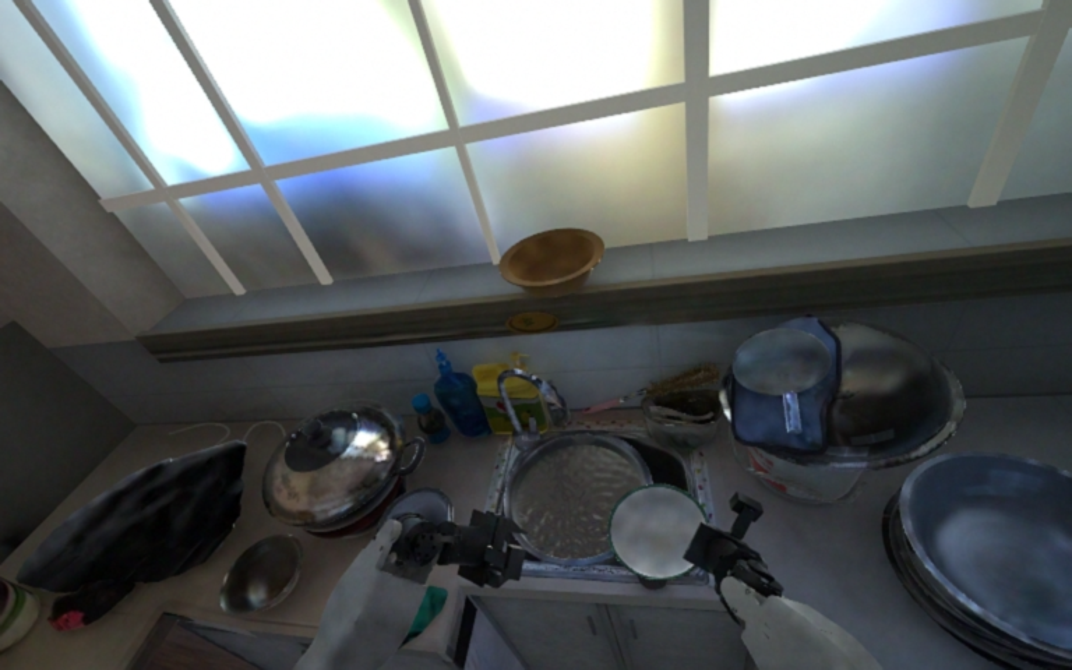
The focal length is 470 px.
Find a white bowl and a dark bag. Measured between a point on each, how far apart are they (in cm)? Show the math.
White bowl: at (646, 538), depth: about 91.8 cm
Dark bag: at (98, 545), depth: about 115.4 cm
Gap in the image plane: about 130.8 cm
Depth gap = 115.4 - 91.8 = 23.6 cm
Distance = sqrt(gap in the image plane^2 + depth gap^2) = sqrt(130.8^2 + 23.6^2) = 132.9 cm
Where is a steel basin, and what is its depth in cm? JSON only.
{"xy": [860, 419], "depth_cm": 72.3}
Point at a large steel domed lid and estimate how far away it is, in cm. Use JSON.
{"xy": [325, 471], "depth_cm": 100.2}
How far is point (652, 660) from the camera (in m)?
1.180
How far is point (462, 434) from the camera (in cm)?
130.3
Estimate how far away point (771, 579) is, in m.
0.613
